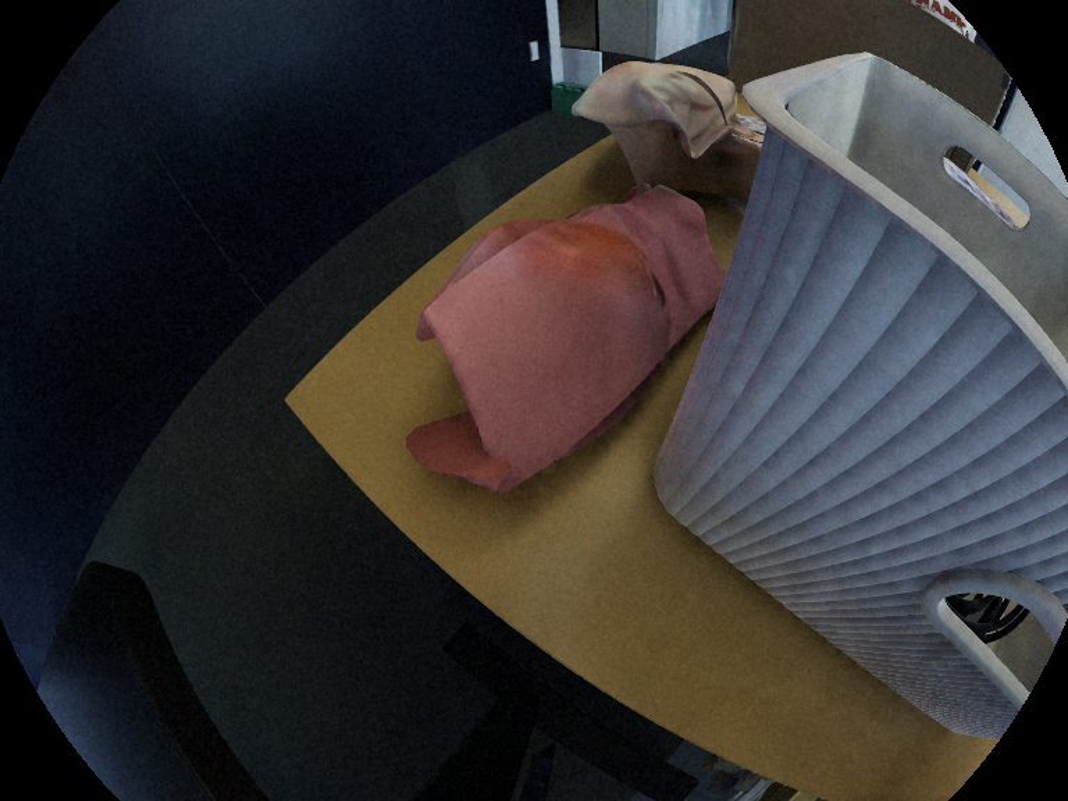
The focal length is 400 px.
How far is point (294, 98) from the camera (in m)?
0.988
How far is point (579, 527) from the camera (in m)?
0.169
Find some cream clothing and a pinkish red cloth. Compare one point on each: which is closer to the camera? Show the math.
Cream clothing: pixel (679, 145), depth ≈ 20.7 cm
Pinkish red cloth: pixel (531, 299), depth ≈ 14.0 cm
Compare the depths: 14.0 < 20.7
Closer: pinkish red cloth
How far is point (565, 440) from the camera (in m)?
0.141
